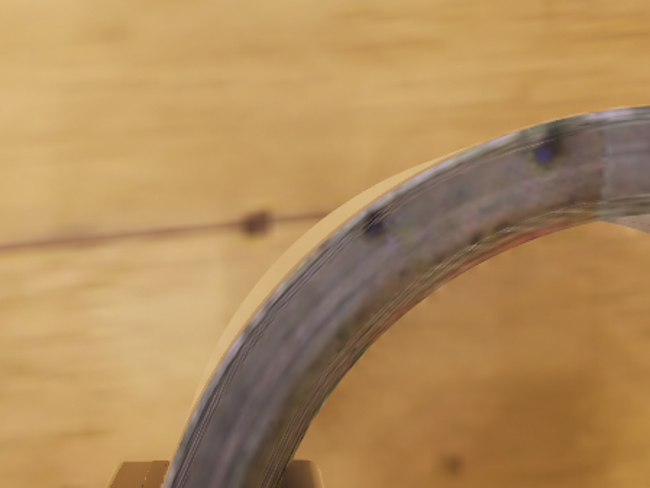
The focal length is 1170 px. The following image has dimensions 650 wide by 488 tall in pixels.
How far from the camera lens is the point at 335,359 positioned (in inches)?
4.26

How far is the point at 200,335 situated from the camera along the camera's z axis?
0.663 feet

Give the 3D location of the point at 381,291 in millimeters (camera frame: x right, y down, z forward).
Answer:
(5, 4, 108)

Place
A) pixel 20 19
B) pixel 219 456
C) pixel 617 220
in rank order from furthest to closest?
1. pixel 20 19
2. pixel 617 220
3. pixel 219 456

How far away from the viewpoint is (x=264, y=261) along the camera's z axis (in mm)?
202

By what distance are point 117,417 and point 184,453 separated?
0.10 m

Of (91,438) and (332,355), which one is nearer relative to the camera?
(332,355)

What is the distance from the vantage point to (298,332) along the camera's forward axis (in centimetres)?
10.8

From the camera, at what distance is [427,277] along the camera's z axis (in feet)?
0.36

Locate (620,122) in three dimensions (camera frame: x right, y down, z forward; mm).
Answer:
(27, -11, 109)

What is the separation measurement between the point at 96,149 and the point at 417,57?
0.188 ft

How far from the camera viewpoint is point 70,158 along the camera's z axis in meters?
0.20

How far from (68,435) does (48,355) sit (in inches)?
0.57

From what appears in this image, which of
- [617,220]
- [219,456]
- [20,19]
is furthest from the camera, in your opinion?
[20,19]

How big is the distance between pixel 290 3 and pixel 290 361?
104mm

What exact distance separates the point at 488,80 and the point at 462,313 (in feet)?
0.13

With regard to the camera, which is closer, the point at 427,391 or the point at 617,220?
the point at 617,220

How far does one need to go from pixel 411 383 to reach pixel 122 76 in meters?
0.07

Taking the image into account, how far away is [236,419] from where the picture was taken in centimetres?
10.8

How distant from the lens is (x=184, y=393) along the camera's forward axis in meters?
0.20

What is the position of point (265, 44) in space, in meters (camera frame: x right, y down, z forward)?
(-0.010, -0.034, 0.199)

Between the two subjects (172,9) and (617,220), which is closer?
(617,220)

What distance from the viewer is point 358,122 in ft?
0.66
